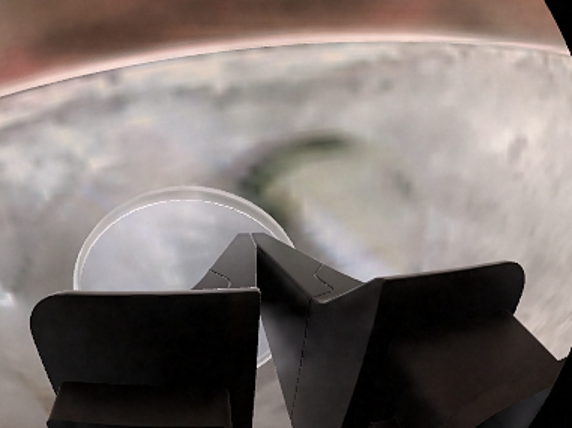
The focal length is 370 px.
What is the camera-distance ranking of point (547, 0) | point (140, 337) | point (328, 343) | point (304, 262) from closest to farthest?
point (547, 0) → point (140, 337) → point (328, 343) → point (304, 262)

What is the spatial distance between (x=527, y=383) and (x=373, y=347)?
0.071ft

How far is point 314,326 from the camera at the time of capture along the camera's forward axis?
0.212 ft

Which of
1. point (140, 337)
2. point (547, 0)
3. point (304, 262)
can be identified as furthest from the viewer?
point (304, 262)

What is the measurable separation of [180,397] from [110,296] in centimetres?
1.6

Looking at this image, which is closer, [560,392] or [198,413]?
[560,392]

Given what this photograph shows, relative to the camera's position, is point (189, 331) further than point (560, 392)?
Yes

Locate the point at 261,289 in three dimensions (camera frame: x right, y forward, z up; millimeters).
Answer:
(-6, 98, -20)

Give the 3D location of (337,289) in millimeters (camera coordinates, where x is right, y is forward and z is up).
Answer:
(10, 70, -14)

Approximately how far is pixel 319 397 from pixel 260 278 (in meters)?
0.041

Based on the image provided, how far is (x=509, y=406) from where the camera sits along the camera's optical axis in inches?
1.21

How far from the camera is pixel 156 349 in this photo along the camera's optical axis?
40 millimetres

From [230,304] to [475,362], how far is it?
0.108 ft

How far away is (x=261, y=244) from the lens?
10.0 cm

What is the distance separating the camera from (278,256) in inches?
3.53

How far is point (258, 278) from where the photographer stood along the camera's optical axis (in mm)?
100

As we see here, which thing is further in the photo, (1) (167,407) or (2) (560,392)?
(1) (167,407)

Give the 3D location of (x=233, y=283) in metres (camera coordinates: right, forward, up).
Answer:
(-0.010, 0.072, -0.014)

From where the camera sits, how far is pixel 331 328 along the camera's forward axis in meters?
0.058

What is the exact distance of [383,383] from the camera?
0.049 m

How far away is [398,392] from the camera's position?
0.044m
